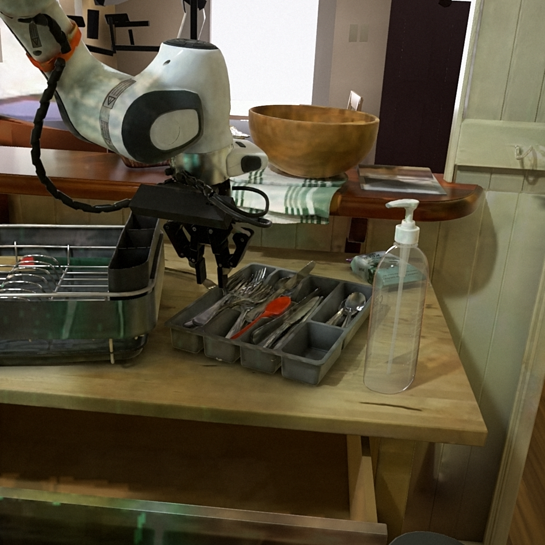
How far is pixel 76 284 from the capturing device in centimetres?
115.6

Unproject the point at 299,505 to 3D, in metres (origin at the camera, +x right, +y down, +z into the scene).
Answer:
(0.042, 0.362, 0.998)

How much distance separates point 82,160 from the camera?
1.454 m

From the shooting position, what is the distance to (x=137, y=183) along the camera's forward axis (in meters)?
1.299

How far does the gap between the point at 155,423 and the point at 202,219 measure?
0.527 metres

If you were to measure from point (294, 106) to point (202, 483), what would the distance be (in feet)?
2.822

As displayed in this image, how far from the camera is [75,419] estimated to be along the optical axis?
1.180 m

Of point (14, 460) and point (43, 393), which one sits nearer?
point (43, 393)

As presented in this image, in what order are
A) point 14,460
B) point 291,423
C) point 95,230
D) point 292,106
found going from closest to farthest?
point 291,423 < point 14,460 < point 95,230 < point 292,106

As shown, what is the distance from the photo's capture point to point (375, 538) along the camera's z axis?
2.361 feet

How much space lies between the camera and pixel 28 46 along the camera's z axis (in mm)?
723

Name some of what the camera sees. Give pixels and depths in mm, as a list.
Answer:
- booklet (390, 181): 1394 mm
- clear pump bottle (393, 292): 832 mm
- wooden bowl (327, 141): 1246 mm
- gray dish rack (38, 314): 866 mm
- metal fork (201, 316): 977 mm
- knife (259, 333): 968 mm

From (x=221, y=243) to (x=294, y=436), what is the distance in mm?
428

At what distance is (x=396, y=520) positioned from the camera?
923 mm

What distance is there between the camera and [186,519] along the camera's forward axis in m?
0.732

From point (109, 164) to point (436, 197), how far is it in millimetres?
712

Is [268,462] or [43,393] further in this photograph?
[268,462]

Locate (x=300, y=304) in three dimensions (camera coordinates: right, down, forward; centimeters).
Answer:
(4.7, 5.4, 108.7)
